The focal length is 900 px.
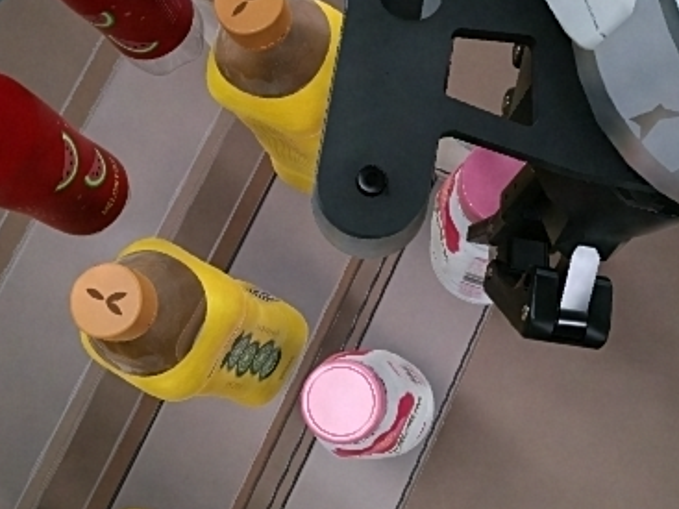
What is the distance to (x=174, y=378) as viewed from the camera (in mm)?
378

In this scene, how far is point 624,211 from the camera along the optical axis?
0.786 ft

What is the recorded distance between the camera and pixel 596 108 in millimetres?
195

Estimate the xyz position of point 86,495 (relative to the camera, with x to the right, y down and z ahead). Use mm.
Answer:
(-178, 168, 651)

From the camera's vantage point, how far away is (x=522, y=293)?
29.3 centimetres

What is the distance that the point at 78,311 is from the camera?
1.119 feet

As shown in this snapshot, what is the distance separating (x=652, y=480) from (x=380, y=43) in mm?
473

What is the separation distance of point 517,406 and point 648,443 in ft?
0.289

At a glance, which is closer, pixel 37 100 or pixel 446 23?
pixel 446 23

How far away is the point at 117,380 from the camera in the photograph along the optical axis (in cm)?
66.2

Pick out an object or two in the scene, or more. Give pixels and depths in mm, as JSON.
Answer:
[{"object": "yellow bottle", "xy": [259, 334], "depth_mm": 453}]

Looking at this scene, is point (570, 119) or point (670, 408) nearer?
point (570, 119)

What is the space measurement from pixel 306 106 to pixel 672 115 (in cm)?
23.8

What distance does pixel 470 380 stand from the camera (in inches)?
24.47

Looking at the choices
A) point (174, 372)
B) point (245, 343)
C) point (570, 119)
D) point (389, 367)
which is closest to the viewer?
point (570, 119)

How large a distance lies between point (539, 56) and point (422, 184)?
1.65 inches

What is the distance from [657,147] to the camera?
0.182 m

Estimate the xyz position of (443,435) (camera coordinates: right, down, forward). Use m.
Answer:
(0.071, 0.123, 0.618)
